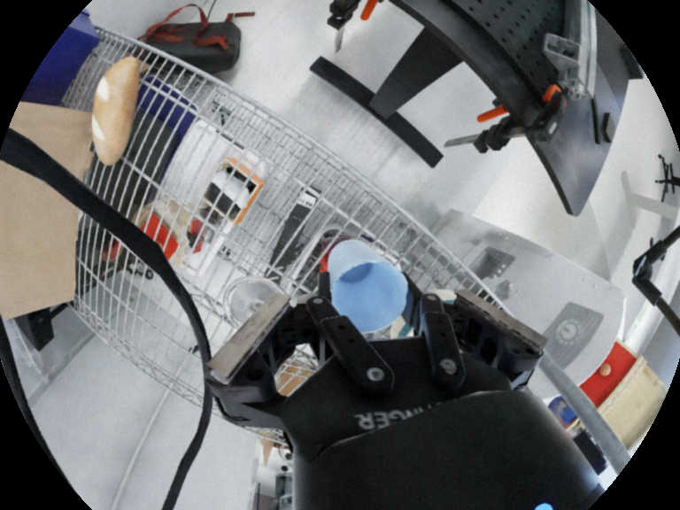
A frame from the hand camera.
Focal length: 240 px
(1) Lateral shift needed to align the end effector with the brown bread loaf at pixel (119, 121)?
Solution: Left by 266 millimeters.
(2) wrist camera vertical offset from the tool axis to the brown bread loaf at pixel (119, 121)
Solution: Up by 166 millimeters.
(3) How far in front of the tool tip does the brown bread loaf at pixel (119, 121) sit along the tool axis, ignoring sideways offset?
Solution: 80 millimeters.
